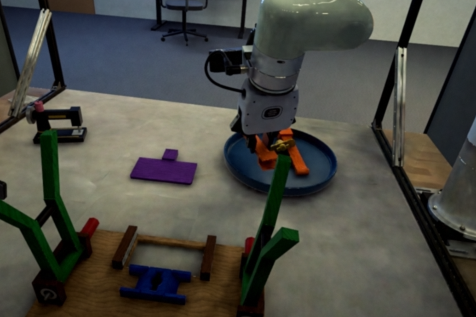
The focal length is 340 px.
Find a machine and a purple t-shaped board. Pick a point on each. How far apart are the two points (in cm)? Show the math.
Machine: at (76, 134), depth ~ 79.1 cm
Purple t-shaped board: at (149, 170), depth ~ 69.9 cm
Offset in the image plane ~ 20.8 cm
Depth offset = 79.1 - 69.9 = 9.2 cm
Straight-line distance = sqrt(offset in the image plane**2 + depth offset**2) = sqrt(20.8**2 + 9.2**2) = 22.7 cm
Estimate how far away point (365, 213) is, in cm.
63.8
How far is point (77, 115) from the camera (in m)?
0.765
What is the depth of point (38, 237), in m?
0.397
